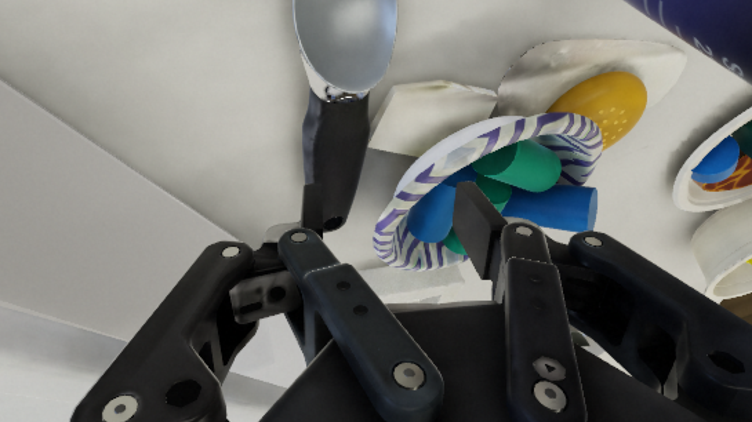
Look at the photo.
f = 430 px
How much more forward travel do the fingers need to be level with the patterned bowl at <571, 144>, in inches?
2.8
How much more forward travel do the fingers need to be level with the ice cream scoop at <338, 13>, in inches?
1.7
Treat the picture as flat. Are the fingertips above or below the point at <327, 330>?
Above
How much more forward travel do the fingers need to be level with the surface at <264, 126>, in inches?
2.7
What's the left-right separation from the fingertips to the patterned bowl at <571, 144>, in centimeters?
right 12.2
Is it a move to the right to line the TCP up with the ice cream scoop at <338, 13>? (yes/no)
No
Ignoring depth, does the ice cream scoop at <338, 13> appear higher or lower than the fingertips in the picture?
Higher
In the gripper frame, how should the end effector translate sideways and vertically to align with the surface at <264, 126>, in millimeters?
left 56, up 10
